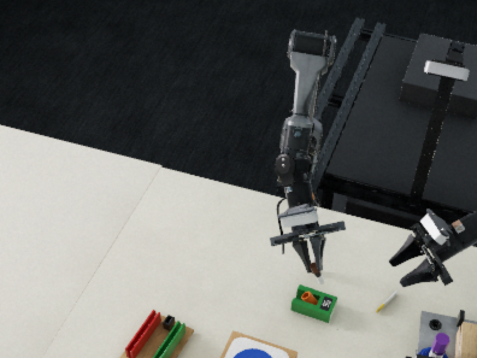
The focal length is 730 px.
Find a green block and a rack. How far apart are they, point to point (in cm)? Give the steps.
Green block: pixel (308, 301), depth ≈ 162.3 cm
Rack: pixel (162, 330), depth ≈ 158.4 cm
Difference in the image plane ≈ 32.6 cm
Depth difference = 162.3 − 158.4 = 3.9 cm
Straight-line distance = √(difference in the image plane² + depth difference²) = √(32.6² + 3.9²) = 32.8 cm
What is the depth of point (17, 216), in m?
1.790
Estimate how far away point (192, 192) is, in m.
1.866
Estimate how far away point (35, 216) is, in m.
1.792
